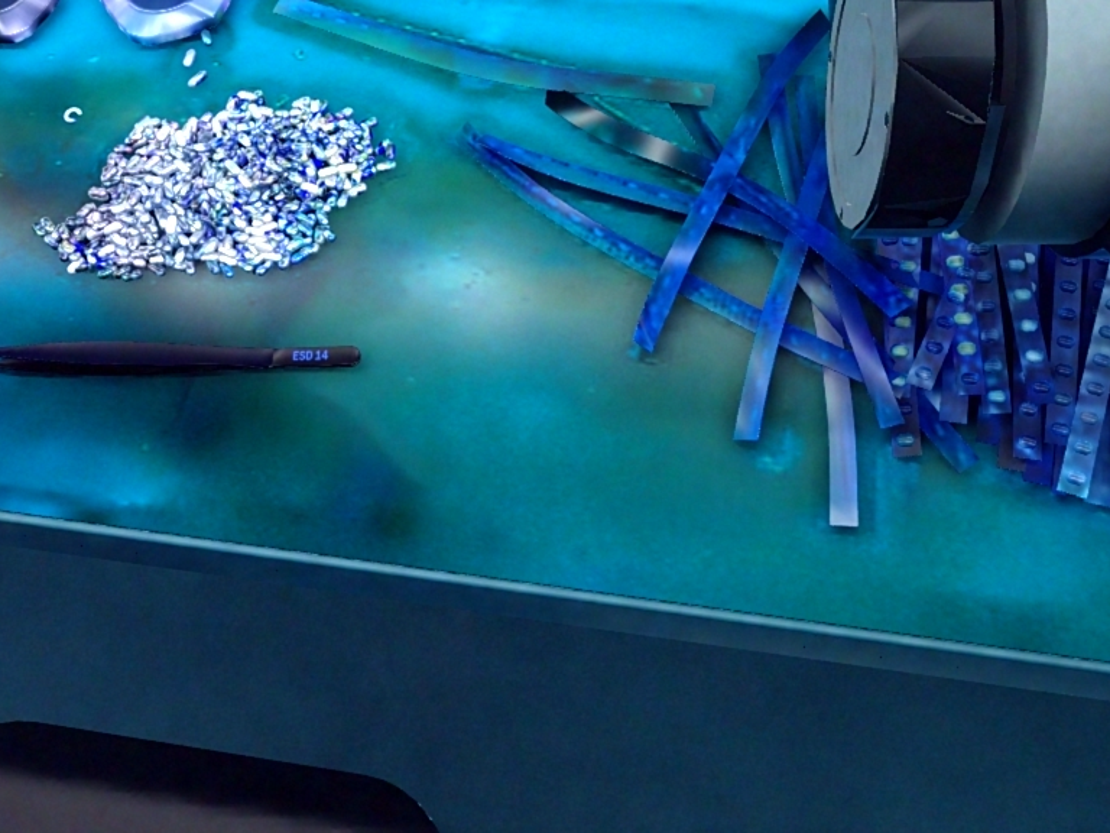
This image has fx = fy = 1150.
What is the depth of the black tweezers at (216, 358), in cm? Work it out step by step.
Actual span: about 12.1 cm
Edge pixels: (14, 358), (361, 358)
Apparent span = 361 - 14 = 347 px
Depth = focal length * actual span / apparent span = 1150 * 12.1 / 347 = 40.1 cm
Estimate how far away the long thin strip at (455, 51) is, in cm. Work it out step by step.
Actual span: about 18.1 cm
Edge pixels: (284, 16), (712, 105)
Apparent span = sqrt((712 - 284)^2 + (105 - 16)^2) = 437 px
Depth = focal length * actual span / apparent span = 1150 * 18.1 / 437 = 47.6 cm
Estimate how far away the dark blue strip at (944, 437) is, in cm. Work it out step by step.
Actual span: about 2.6 cm
Edge pixels: (917, 406), (969, 466)
Apparent span = sqrt((969 - 917)^2 + (466 - 406)^2) = 79 px
Depth = focal length * actual span / apparent span = 1150 * 2.6 / 79 = 37.8 cm
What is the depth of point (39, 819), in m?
0.774
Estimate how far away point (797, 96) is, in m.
0.446
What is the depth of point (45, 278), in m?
0.432
